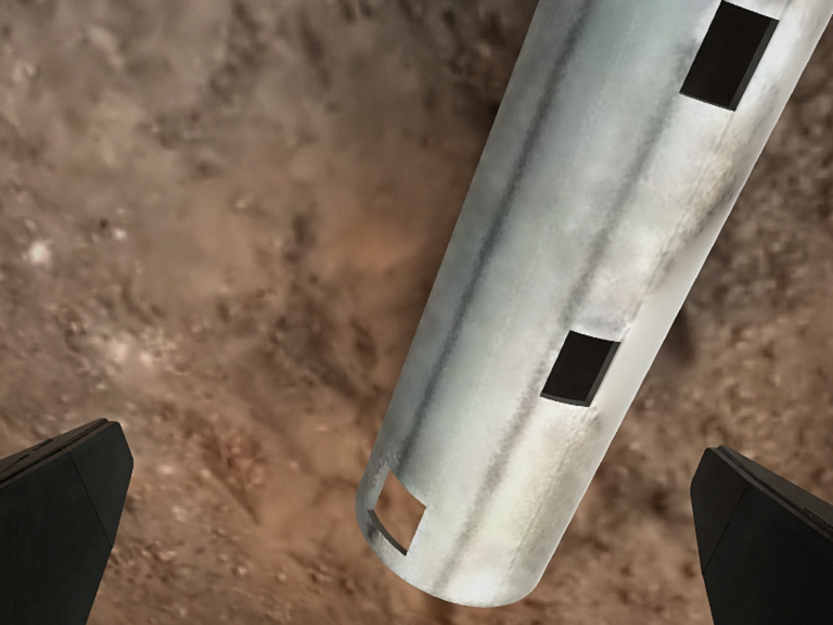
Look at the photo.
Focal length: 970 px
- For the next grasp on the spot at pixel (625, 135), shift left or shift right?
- right
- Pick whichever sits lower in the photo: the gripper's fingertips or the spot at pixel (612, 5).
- the gripper's fingertips
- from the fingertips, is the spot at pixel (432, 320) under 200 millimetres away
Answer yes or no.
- yes
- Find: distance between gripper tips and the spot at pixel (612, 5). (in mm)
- 104 millimetres
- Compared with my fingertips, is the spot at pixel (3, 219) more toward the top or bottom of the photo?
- top
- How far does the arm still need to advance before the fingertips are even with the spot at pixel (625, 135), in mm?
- 83 millimetres
